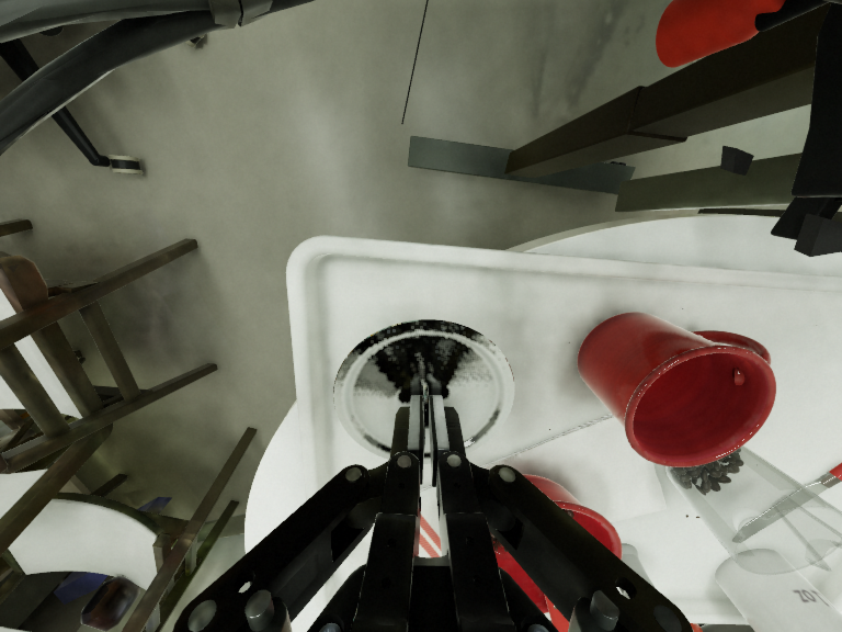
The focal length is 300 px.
From the fingertips, the distance to the clear plastic measuring cup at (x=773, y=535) comes to 35.2 centimetres.
In gripper coordinates, the offset from the fingertips to the red mug at (x=702, y=418) is 20.4 centimetres to the right, 4.7 centimetres down and 4.7 centimetres forward.
